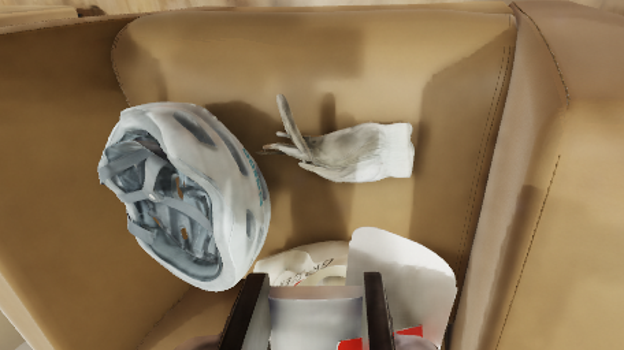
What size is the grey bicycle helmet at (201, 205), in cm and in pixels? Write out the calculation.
True span ≈ 22.2 cm
Endpoints: (120, 119), (253, 261)
Span in pixels = √((253 - 120)² + (261 - 119)²) = 195 px
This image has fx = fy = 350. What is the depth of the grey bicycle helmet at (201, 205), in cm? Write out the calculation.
Distance = focal length × true span / span in pixels = 350 × 22.2 / 195 = 39.8 cm
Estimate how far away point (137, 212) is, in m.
0.479
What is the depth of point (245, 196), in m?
0.400
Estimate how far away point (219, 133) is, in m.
0.414
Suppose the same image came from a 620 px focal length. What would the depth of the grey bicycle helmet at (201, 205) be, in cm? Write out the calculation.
Distance = focal length × true span / span in pixels = 620 × 22.2 / 195 = 70.6 cm
